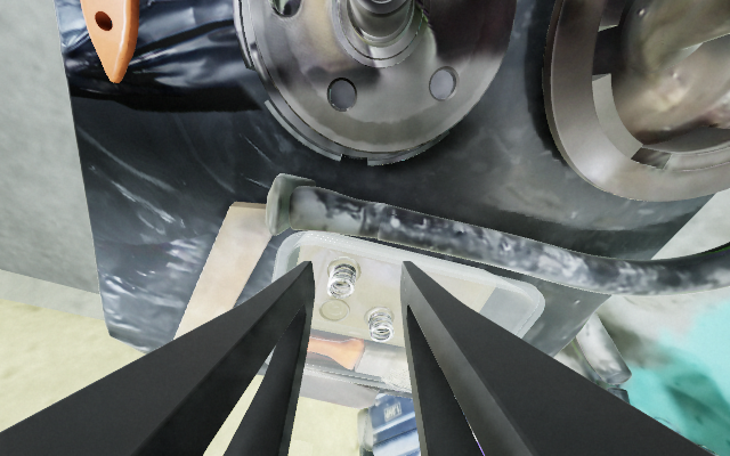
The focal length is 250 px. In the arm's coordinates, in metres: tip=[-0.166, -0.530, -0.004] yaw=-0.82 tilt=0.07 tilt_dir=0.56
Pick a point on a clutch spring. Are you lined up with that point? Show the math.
Clutch spring: pixel (353, 278)
Spot straight below the gripper: (358, 221)
Error right in the image ≈ -0.005 m
Error up in the image ≈ -0.054 m
Image right, in the arm's axes = (cos(yaw), sin(yaw)) = (cos(-0.82), sin(-0.82)) = (0.682, -0.731)
Image up, in the arm's axes = (-sin(yaw), cos(yaw)) = (0.731, 0.682)
Move = error right * image right + error up * image up = -0.005 * (0.682, -0.731) + (-0.054) * (0.731, 0.682) = (-0.043, -0.033) m
Goal = tip + move = (-0.166, -0.530) + (-0.043, -0.033) = (-0.209, -0.563) m
Distance to move = sqrt((-0.043)^2 + (-0.033)^2) = 0.054 m
Lined up (within 0.02 m)? 0.054 >= 0.02, so no
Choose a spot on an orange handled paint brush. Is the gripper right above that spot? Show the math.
Orange handled paint brush: pixel (103, 35)
Spot straight below the gripper: (358, 221)
Error right in the image ≈ -0.121 m
Error up in the image ≈ 0.084 m
Image right, in the arm's axes = (cos(yaw), sin(yaw)) = (cos(-0.82), sin(-0.82)) = (0.682, -0.731)
Image up, in the arm's axes = (-sin(yaw), cos(yaw)) = (0.731, 0.682)
Move = error right * image right + error up * image up = -0.121 * (0.682, -0.731) + 0.084 * (0.731, 0.682) = (-0.021, 0.146) m
Goal = tip + move = (-0.166, -0.530) + (-0.021, 0.146) = (-0.187, -0.384) m
Distance to move = sqrt((-0.021)^2 + 0.146^2) = 0.148 m
Lined up (within 0.02 m)? 0.148 >= 0.02, so no
